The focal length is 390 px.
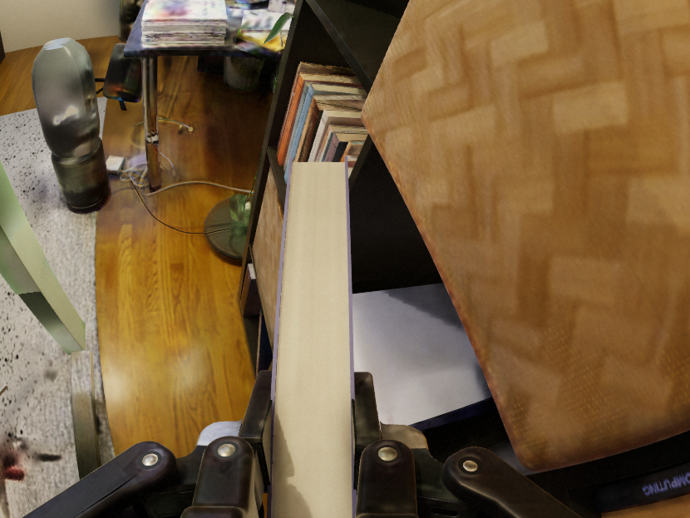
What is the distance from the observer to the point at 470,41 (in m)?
0.190

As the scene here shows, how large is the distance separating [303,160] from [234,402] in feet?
2.845

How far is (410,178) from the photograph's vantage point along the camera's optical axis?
26.5cm

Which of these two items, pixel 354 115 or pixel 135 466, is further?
pixel 354 115

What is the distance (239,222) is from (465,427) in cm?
123.6

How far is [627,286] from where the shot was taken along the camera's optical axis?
0.423ft

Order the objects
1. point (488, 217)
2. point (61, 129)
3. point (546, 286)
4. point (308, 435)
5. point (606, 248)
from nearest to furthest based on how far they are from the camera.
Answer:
point (308, 435), point (606, 248), point (546, 286), point (488, 217), point (61, 129)

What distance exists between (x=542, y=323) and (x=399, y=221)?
0.376 meters

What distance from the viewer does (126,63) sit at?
4.588 ft

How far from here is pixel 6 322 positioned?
39.89 inches

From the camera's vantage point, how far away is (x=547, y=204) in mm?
164

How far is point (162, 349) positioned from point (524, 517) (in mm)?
1331

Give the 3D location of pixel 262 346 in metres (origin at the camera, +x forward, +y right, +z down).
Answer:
(1.117, -0.246, 0.259)

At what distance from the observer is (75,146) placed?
111.1 centimetres

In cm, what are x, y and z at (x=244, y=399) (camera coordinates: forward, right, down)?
(118.7, -32.9, 45.9)

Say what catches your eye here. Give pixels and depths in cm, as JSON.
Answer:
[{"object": "thick book", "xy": [315, 464], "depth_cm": 9.7}]

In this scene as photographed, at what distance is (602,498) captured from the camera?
18.2 centimetres

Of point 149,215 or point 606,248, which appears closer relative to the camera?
point 606,248
